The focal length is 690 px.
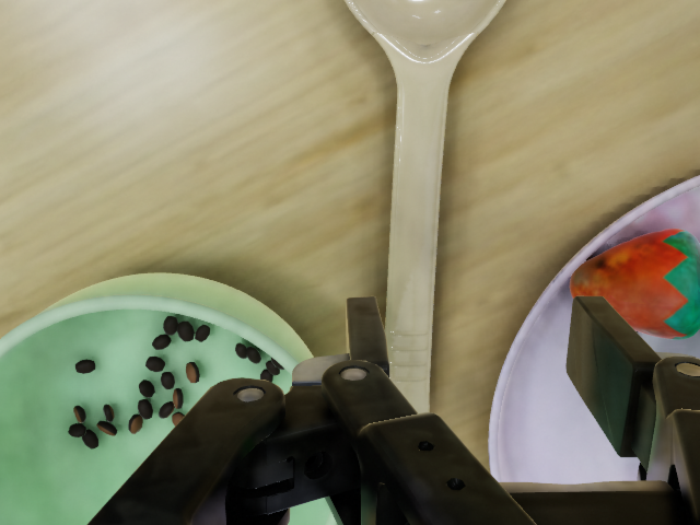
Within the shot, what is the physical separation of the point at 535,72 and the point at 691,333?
0.384 ft

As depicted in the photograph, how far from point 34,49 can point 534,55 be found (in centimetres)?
19.3

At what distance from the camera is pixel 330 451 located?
4.78 inches

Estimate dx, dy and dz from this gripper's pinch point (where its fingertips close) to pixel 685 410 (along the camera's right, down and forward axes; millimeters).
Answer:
(21, 6, -68)

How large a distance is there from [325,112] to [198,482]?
0.20m

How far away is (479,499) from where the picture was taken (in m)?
0.09

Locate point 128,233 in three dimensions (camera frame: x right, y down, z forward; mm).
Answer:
(-93, -12, 291)

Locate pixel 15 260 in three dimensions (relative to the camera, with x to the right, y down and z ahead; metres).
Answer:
(-0.142, -0.001, 0.294)

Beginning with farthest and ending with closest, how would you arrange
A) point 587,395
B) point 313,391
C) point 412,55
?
1. point 412,55
2. point 587,395
3. point 313,391

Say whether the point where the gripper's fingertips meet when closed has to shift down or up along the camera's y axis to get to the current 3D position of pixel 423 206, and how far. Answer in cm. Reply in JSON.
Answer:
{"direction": "up", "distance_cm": 3.8}

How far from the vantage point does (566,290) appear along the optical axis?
0.986ft

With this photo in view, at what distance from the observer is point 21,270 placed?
296 millimetres

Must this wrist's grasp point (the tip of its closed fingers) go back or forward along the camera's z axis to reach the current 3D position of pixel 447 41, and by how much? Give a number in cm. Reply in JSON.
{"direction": "forward", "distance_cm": 7.1}

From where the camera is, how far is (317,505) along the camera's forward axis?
300 mm

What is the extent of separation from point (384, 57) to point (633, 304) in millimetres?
136

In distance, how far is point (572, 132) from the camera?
0.28m

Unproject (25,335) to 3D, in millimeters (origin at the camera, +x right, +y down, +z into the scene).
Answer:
(-115, 26, 246)

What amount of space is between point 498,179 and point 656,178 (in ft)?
0.22

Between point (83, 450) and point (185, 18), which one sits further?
point (83, 450)

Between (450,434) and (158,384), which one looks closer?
(450,434)

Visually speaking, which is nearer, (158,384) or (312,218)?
(312,218)

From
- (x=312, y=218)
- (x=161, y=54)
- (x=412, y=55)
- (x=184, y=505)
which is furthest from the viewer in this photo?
(x=312, y=218)

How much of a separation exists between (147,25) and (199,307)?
0.11 metres

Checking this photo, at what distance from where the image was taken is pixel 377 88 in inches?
10.72

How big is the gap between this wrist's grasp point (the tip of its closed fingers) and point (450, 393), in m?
0.15

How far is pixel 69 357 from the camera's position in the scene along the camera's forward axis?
1.001 feet

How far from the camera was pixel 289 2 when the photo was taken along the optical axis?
0.856ft
